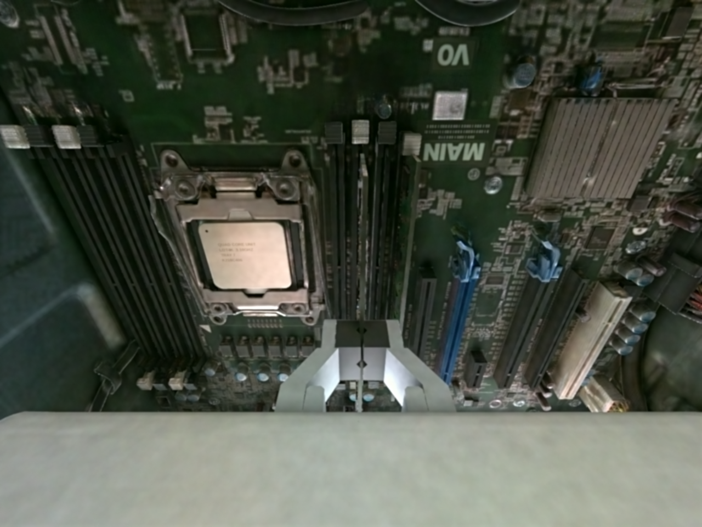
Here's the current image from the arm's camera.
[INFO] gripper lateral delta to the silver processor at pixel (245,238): 5.6 centimetres left
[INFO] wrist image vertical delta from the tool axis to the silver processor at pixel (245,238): 2.4 centimetres up
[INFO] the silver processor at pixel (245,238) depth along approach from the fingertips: 3.9 centimetres
